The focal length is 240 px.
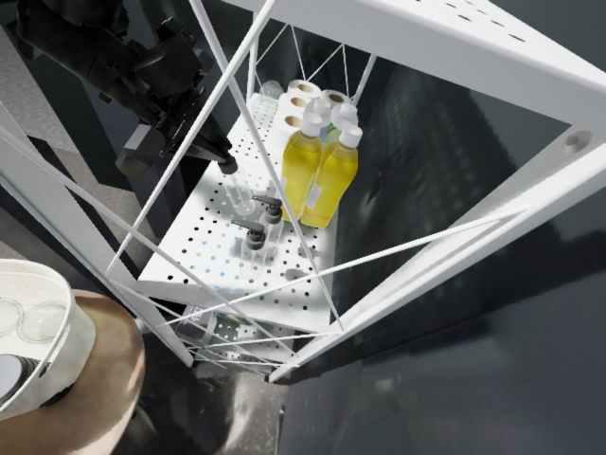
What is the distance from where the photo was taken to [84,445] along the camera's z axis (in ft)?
1.599

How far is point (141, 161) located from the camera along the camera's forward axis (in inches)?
9.43

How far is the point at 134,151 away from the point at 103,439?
0.635m

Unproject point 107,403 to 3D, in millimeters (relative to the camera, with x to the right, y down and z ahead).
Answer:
(-436, 392, 530)

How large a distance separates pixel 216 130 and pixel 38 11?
17.1 centimetres

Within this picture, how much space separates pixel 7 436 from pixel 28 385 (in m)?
0.249

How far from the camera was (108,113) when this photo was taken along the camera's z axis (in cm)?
72.8

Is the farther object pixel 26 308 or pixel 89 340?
pixel 26 308

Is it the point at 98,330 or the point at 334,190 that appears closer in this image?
the point at 334,190

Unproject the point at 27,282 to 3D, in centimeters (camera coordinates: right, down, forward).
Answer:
(-58.8, 11.8, 50.8)

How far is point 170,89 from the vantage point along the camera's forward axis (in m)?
0.239

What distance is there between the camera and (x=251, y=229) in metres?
0.311

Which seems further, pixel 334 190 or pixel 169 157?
pixel 169 157

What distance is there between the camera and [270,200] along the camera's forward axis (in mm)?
343

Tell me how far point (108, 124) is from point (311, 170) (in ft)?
2.549

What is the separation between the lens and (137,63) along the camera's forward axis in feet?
0.793

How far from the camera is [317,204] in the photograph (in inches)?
17.86
